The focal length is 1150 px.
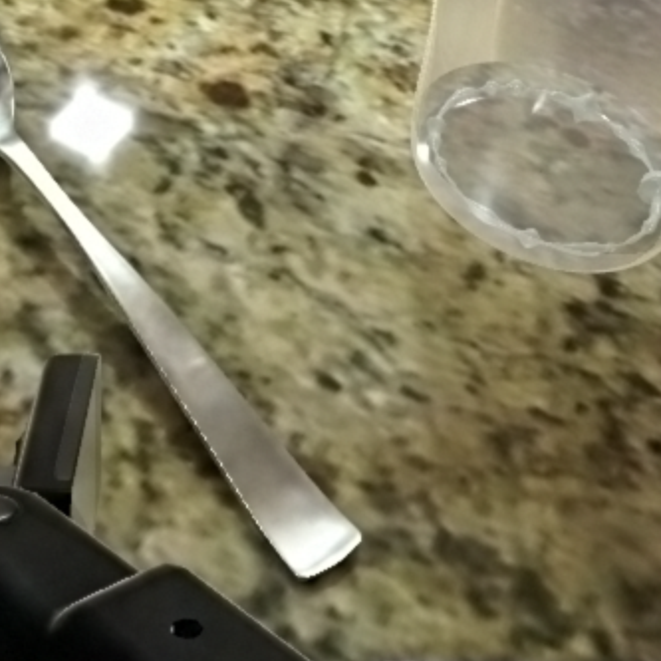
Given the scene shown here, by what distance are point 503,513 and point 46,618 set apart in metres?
0.143

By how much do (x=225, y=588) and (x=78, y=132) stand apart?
11.5cm

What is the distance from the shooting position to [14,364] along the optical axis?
220 mm

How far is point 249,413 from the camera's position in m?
0.222

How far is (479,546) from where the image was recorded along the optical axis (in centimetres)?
22.3

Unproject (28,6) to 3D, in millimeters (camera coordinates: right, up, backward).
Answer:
(-78, 84, -286)

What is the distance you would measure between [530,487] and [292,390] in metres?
0.049

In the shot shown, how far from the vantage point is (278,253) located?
255 mm

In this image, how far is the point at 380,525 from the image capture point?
22.0 cm

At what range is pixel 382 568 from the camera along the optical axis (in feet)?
0.705

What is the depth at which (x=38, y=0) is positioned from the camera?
288 mm

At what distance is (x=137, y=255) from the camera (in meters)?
0.244

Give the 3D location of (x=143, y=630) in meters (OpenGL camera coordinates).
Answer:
(-0.015, -0.023, -0.091)

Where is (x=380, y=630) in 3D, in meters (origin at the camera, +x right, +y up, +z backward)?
(0.008, -0.051, -0.208)

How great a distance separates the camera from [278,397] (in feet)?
0.759

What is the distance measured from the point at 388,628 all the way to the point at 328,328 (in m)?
0.064
